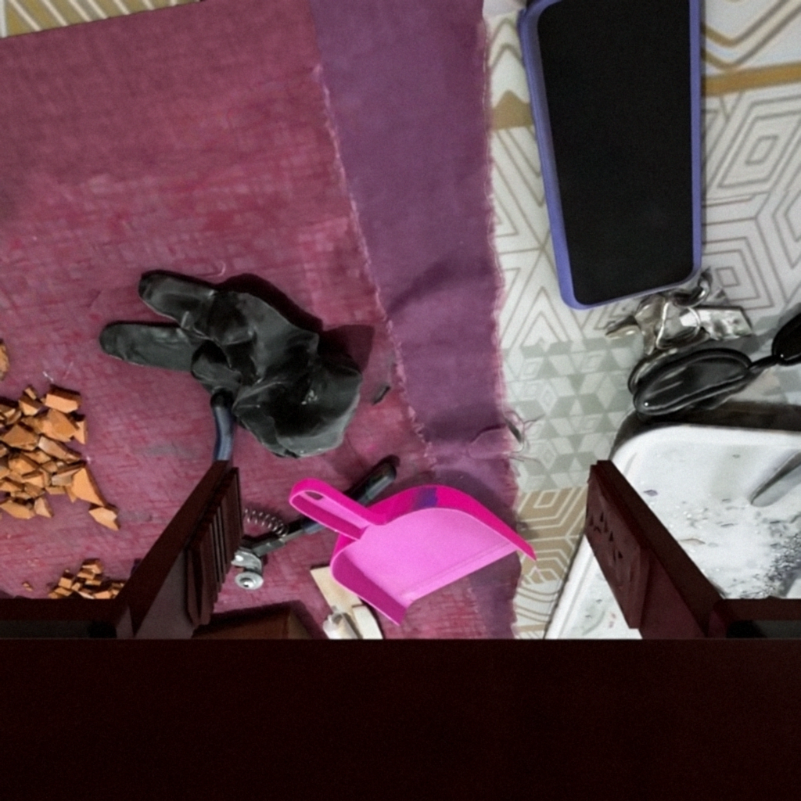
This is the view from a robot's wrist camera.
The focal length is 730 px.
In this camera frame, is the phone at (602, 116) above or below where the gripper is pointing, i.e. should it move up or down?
Up.
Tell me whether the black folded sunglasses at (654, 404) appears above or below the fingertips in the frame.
Above.
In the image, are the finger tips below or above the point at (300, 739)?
Above.
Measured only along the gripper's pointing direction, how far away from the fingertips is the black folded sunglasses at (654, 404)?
10.0 inches.
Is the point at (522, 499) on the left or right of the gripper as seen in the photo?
Right.
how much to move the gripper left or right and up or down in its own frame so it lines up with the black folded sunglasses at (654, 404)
6.2 inches right, 2.5 inches down.
